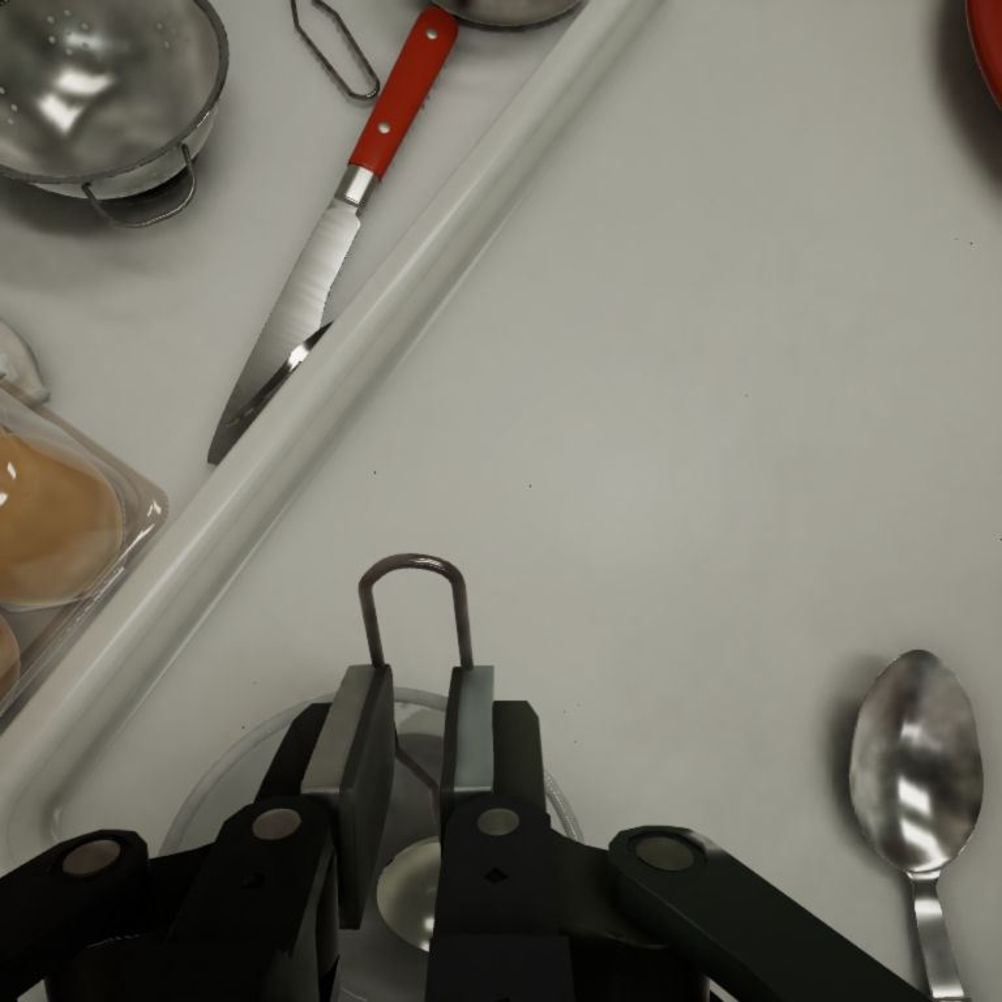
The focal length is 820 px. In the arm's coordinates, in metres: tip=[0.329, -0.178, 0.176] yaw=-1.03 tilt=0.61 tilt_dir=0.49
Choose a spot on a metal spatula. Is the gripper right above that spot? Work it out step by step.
Metal spatula: pixel (292, 5)
Going straight down, the gripper lands at: (445, 744)
Error right in the picture ≈ -0.071 m
Error up in the picture ≈ 0.301 m
Picture right, in the arm's axes = (cos(yaw), sin(yaw)) = (cos(-1.03), sin(-1.03)) = (0.515, -0.857)
Picture up, in the arm's axes = (-sin(yaw), cos(yaw)) = (0.857, 0.515)
Move = error right × picture right + error up × picture up = -0.071 × (0.515, -0.857) + 0.301 × (0.857, 0.515) = (0.221, 0.216) m
Goal = tip + move = (0.329, -0.178) + (0.221, 0.216) = (0.550, 0.038) m
Length of the move = √(0.221² + 0.216²) = 0.309 m
Lined up (within 0.02 m)? 0.309 ≥ 0.02, so no
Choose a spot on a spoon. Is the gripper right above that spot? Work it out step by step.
Spoon: pixel (924, 716)
Going straight down, the gripper lands at: (445, 744)
Error right in the picture ≈ 0.141 m
Error up in the picture ≈ 0.008 m
Picture right, in the arm's axes = (cos(yaw), sin(yaw)) = (cos(-1.03), sin(-1.03)) = (0.515, -0.857)
Picture up, in the arm's axes = (-sin(yaw), cos(yaw)) = (0.857, 0.515)
Move = error right × picture right + error up × picture up = 0.141 × (0.515, -0.857) + 0.008 × (0.857, 0.515) = (0.079, -0.117) m
Goal = tip + move = (0.329, -0.178) + (0.079, -0.117) = (0.408, -0.295) m
Length of the move = √(0.079² + (-0.117)²) = 0.141 m
Lined up (within 0.02 m)? 0.141 ≥ 0.02, so no
